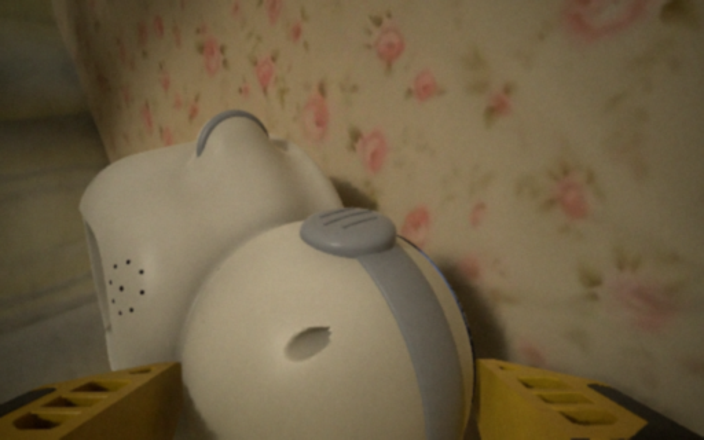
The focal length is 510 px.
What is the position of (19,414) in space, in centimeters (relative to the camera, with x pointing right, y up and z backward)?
(-7.0, -4.1, -10.8)

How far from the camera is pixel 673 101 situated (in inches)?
5.58

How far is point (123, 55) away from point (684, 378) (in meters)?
0.501

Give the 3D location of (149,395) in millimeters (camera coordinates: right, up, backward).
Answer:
(-52, -45, -132)

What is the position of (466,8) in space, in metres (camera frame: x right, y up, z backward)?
(0.042, 0.077, -0.186)

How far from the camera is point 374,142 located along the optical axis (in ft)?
0.785

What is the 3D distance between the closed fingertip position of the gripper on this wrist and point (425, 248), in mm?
88

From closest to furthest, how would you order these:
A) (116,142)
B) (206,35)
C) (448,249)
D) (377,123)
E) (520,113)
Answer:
1. (520,113)
2. (448,249)
3. (377,123)
4. (206,35)
5. (116,142)

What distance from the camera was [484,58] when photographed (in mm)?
184

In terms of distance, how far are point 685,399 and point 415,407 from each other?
0.292 ft

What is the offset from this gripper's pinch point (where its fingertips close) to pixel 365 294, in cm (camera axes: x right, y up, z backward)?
(1.0, 3.1, 3.0)

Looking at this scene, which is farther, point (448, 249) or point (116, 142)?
point (116, 142)

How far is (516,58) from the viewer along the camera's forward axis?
0.574 feet

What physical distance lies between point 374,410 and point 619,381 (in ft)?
0.312

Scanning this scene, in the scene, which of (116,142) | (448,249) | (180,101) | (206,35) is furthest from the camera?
(116,142)

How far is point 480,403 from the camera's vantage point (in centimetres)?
14.9

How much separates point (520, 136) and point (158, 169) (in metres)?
0.126

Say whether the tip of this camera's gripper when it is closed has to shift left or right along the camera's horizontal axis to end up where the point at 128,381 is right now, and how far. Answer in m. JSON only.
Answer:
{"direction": "left", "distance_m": 0.051}

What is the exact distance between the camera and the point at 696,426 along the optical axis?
0.152m

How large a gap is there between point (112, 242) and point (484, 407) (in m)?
0.123

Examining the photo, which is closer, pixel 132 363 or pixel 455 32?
pixel 132 363

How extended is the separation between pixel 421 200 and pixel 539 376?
103 mm

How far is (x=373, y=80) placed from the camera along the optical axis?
0.231m

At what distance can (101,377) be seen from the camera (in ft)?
0.443

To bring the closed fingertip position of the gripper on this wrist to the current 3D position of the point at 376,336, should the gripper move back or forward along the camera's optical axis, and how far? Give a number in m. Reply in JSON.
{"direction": "back", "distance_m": 0.034}

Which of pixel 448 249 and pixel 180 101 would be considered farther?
pixel 180 101

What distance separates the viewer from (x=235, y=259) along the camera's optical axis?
0.148 m
